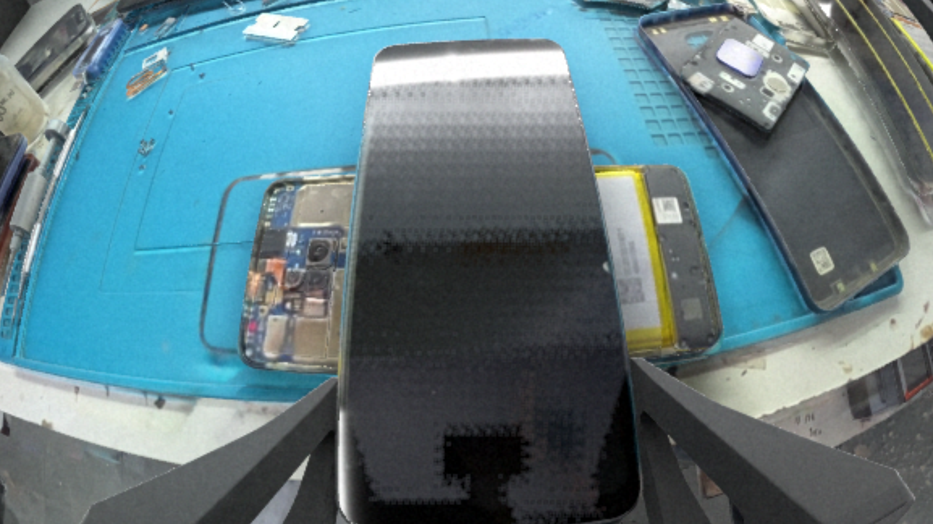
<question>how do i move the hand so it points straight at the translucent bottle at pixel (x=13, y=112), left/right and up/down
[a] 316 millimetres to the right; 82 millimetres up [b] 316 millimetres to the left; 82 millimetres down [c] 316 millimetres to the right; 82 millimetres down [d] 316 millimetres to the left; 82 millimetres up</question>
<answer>d</answer>
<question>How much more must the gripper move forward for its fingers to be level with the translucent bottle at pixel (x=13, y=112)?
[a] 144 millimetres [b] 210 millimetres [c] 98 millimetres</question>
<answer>c</answer>
